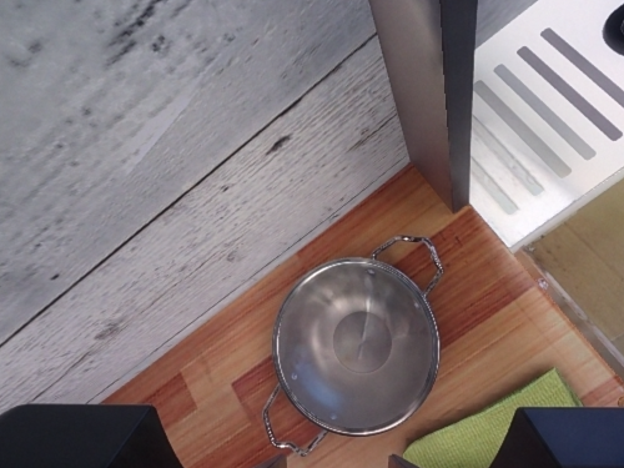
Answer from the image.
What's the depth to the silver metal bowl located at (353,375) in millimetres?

229 mm

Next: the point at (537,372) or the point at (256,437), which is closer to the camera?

the point at (537,372)

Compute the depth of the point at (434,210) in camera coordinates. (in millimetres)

235 mm

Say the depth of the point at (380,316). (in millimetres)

232 mm

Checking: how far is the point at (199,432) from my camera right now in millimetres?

259 mm

